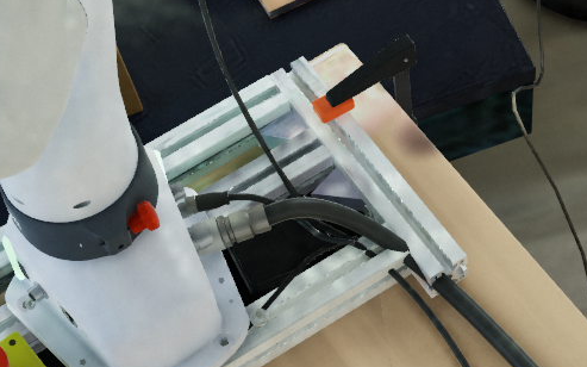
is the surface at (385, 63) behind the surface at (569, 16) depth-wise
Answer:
No
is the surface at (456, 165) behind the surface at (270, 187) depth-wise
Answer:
Yes
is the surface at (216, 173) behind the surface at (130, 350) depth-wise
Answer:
Yes
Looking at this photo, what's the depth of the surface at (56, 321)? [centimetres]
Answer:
136
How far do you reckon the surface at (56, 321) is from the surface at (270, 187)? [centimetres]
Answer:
22
